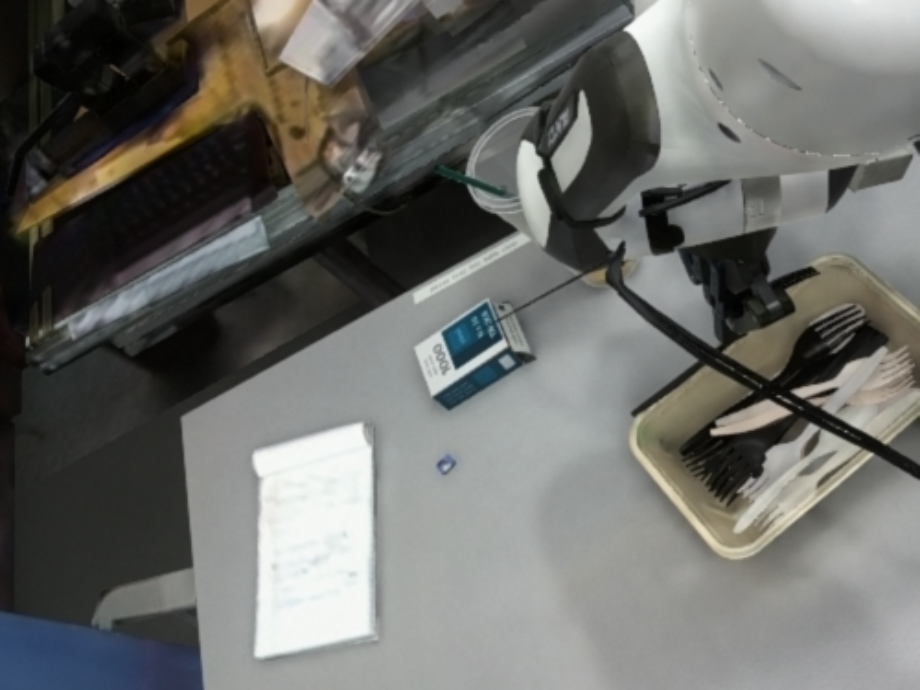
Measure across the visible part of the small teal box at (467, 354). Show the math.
Actual size ~ 10.0 cm
Endpoints: (425, 380), (518, 324)
Apparent size = sqrt((518 - 425)**2 + (380 - 324)**2) = 109 px
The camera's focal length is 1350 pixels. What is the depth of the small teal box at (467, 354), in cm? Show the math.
Depth = focal length * actual size / apparent size = 1350 * 10.0 / 109 = 123.9 cm
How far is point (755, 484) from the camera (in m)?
1.018
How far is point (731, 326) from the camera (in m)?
0.967
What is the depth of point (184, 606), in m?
1.409
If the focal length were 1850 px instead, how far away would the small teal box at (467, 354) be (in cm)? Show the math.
Depth = focal length * actual size / apparent size = 1850 * 10.0 / 109 = 169.7 cm
